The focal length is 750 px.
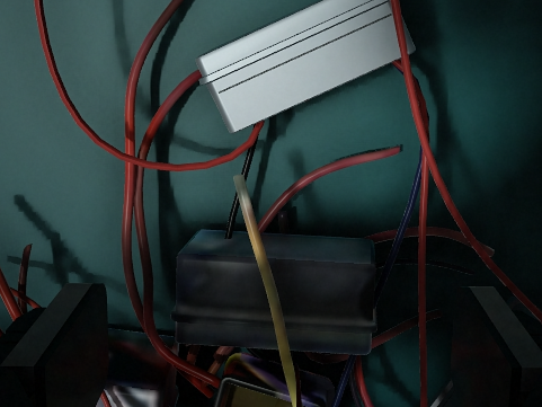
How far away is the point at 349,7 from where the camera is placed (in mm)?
152

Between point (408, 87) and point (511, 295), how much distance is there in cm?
7.4

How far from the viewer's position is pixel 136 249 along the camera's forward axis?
196 mm

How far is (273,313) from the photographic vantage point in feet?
0.531

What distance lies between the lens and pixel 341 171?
19.0 cm

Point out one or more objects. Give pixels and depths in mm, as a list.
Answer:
- grey module [325, 301]: 165 mm

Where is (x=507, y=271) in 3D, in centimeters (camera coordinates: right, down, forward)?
(6.3, 1.8, 19.6)

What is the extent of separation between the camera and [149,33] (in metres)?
0.174

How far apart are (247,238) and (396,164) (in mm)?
43

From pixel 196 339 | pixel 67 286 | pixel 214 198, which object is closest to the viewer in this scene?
pixel 67 286

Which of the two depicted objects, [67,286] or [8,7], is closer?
[67,286]

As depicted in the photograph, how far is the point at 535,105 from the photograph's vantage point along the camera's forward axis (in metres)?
0.184

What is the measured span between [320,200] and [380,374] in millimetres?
52

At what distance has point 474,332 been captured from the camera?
0.136m

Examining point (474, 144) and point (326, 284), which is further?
point (474, 144)

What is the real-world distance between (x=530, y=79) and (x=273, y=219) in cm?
7.4

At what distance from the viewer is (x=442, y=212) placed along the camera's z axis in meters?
0.192

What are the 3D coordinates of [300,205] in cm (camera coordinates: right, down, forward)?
(0.8, 0.1, 19.2)
